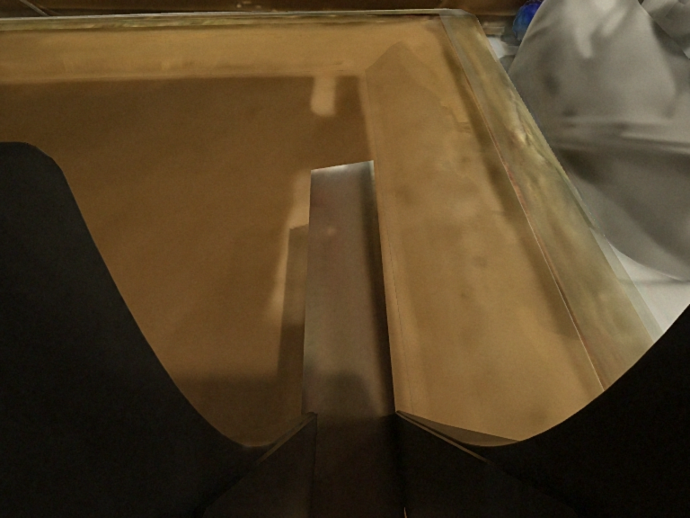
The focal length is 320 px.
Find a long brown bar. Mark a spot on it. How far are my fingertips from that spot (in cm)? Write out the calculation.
Where the fingertips would meet: at (352, 422), depth ≈ 11.1 cm
Long brown bar: at (335, 232), depth ≈ 14.3 cm
Ahead = object depth − fingertip depth = 14.3 − 11.1 = 3.2 cm
Right of the fingertips ≈ -0.7 cm
Down from the fingertips ≈ -7.0 cm
Straight-line distance = √(ahead² + right² + down²) = √(3.2² + (-0.7)² + (-7.0)²) = 7.7 cm
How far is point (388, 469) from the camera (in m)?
0.095
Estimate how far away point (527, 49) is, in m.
0.333
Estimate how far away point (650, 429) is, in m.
0.022
